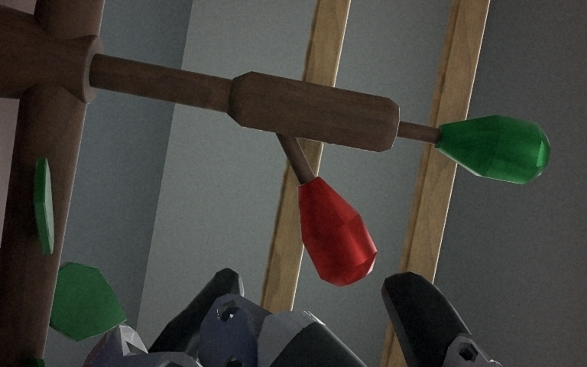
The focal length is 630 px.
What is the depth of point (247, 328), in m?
0.073
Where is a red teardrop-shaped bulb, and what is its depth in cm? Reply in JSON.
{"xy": [326, 228], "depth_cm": 14.6}
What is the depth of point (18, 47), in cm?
13.7
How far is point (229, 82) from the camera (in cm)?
14.7
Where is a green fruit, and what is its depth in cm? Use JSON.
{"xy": [494, 134], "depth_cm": 14.6}
